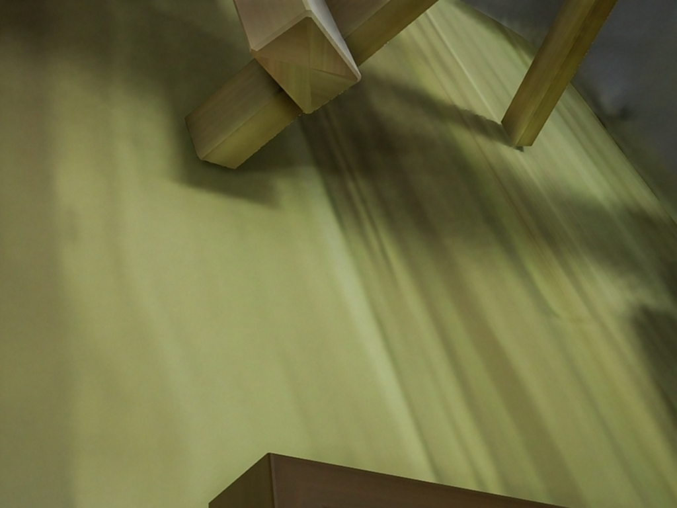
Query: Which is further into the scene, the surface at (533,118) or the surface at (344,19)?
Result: the surface at (533,118)
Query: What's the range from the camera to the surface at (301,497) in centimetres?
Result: approx. 9 cm
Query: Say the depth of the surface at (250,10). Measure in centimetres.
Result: approx. 16 cm
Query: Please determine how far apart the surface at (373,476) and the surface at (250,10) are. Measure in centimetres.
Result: approx. 10 cm
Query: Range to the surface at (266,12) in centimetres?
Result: approx. 15 cm
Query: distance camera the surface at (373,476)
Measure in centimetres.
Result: approx. 11 cm
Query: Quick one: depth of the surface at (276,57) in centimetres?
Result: approx. 15 cm
